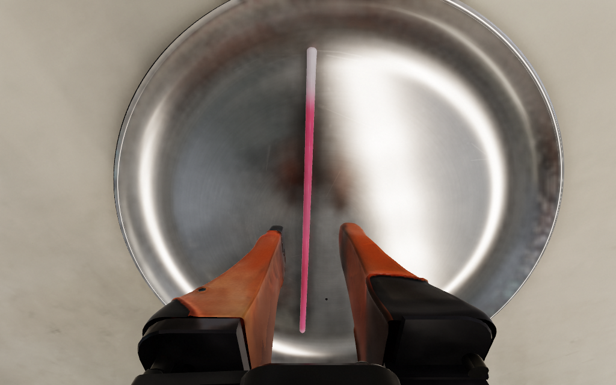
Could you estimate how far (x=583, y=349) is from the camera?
7.56 inches

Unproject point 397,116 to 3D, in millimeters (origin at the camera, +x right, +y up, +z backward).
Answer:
(50, 42, -126)

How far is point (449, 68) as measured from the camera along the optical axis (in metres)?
0.11

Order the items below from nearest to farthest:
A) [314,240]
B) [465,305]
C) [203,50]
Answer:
[465,305] < [203,50] < [314,240]

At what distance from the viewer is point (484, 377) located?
55mm

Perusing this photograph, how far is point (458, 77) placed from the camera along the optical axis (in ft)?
0.38

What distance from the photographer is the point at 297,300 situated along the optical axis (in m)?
0.18

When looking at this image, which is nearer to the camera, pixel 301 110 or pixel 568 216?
pixel 301 110

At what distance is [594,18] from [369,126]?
0.371ft

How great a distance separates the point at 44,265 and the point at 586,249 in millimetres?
398

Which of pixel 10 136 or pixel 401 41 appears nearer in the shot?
pixel 401 41

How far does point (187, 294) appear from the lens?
0.210 feet

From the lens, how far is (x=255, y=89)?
0.404 ft

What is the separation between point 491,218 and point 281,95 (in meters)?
0.15

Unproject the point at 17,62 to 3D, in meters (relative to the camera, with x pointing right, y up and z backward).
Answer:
(-0.159, 0.071, -0.124)

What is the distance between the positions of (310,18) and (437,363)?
0.447ft

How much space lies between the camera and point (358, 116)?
12.7cm
